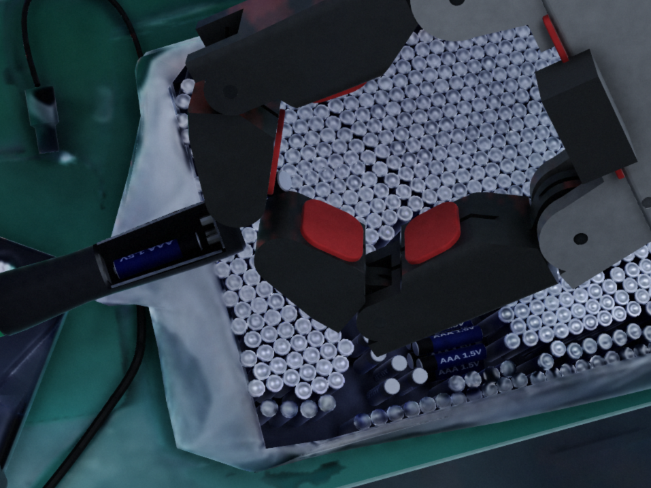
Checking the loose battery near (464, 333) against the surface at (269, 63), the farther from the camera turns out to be the loose battery near (464, 333).
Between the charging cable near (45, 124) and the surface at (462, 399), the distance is 29.4 cm.
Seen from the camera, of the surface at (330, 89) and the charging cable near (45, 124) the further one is the charging cable near (45, 124).
